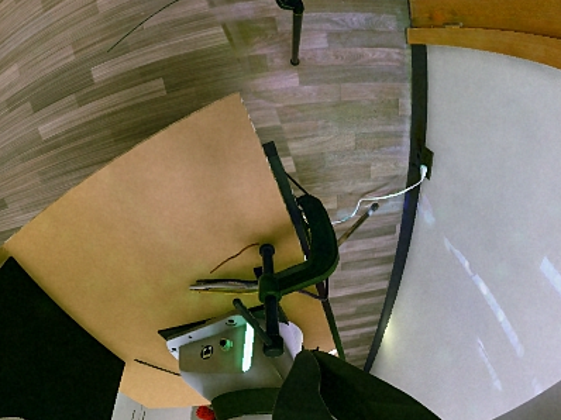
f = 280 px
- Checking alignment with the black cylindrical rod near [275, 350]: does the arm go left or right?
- Pretty sure it's left.
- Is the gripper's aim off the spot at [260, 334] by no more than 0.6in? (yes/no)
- no
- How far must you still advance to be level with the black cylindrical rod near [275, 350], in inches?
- Roughly 2.6in.
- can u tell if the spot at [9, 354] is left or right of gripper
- Easy: left.
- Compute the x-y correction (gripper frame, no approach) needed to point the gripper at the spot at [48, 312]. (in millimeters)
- Aligning the claw with the spot at [48, 312] in the gripper's frame takes 362mm to the left and 40mm down.
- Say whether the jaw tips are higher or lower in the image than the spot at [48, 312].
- The jaw tips are lower in the image.
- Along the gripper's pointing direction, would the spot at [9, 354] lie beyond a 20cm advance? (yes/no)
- no
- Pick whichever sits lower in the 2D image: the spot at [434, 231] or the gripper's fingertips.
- The gripper's fingertips are lower in the 2D image.
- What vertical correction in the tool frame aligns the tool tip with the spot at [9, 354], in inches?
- The TCP, moving up or down in gripper coordinates to center on the spot at [9, 354], needs to go 3.5in down.
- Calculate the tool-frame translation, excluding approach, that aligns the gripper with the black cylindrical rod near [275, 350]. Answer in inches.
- It's 0.5in to the left and 0.6in down in the gripper's frame.
